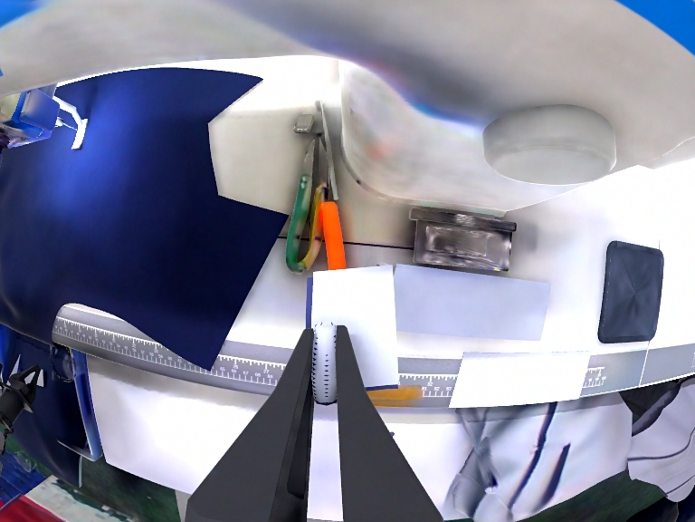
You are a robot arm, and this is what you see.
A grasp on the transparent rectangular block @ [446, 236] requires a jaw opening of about 4 centimetres.
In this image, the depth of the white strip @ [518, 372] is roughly 23 centimetres.
